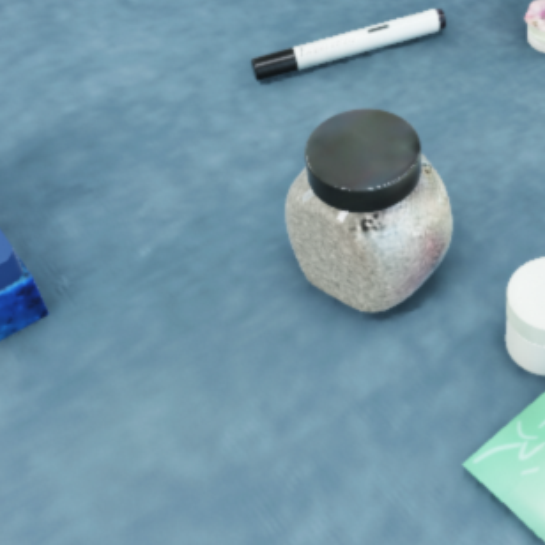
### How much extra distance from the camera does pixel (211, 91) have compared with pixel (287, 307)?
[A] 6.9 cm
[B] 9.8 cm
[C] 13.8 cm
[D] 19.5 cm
C

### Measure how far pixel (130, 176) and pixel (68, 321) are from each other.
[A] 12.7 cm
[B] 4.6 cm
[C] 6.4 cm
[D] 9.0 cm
A

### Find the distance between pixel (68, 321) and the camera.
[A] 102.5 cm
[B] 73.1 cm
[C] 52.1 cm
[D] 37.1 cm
B

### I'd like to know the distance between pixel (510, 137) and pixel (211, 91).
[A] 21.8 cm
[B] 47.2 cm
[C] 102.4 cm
A

